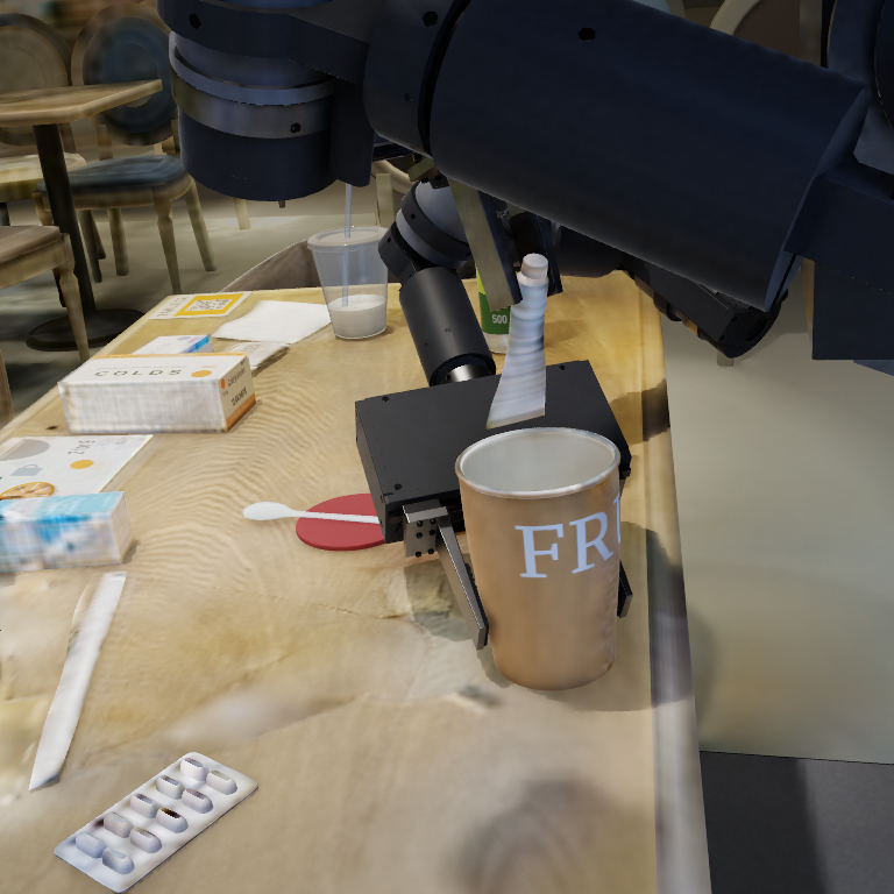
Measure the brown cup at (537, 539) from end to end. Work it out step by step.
Real size: about 14.9 cm
Edges: (537, 427), (537, 690)
Size in pixels = 690 - 427 = 263 px
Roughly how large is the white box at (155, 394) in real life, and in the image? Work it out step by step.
Real size: about 17.7 cm
Edges: (60, 396), (254, 392)
Size in pixels = sqrt((254 - 60)^2 + (396 - 392)^2) = 194 px
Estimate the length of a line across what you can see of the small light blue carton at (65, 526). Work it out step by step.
Real size: about 5.4 cm
Edges: (63, 495), (68, 567)
Size in pixels = sqrt((68 - 63)^2 + (567 - 495)^2) = 72 px
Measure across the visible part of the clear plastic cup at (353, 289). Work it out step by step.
Real size: about 7.1 cm
Edges: (324, 298), (387, 280)
Size in pixels = sqrt((387 - 324)^2 + (298 - 280)^2) = 66 px
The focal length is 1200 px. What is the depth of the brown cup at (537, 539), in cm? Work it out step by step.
Depth = focal length * real size / size in pixels = 1200 * 14.9 / 263 = 68.0 cm
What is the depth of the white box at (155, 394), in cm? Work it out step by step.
Depth = focal length * real size / size in pixels = 1200 * 17.7 / 194 = 109.5 cm
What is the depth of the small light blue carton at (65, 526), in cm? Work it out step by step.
Depth = focal length * real size / size in pixels = 1200 * 5.4 / 72 = 90.0 cm
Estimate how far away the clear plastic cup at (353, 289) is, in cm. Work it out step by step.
Depth = focal length * real size / size in pixels = 1200 * 7.1 / 66 = 129.1 cm
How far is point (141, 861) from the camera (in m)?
0.573
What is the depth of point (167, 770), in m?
0.637
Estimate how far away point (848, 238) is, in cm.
34.2
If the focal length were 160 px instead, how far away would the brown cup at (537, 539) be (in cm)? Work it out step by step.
Depth = focal length * real size / size in pixels = 160 * 14.9 / 263 = 9.1 cm
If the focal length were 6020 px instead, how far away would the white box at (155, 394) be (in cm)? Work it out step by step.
Depth = focal length * real size / size in pixels = 6020 * 17.7 / 194 = 549.2 cm
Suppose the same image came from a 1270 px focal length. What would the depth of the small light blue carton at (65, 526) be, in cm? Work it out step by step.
Depth = focal length * real size / size in pixels = 1270 * 5.4 / 72 = 95.2 cm
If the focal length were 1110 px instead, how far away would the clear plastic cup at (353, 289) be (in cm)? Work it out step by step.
Depth = focal length * real size / size in pixels = 1110 * 7.1 / 66 = 119.4 cm
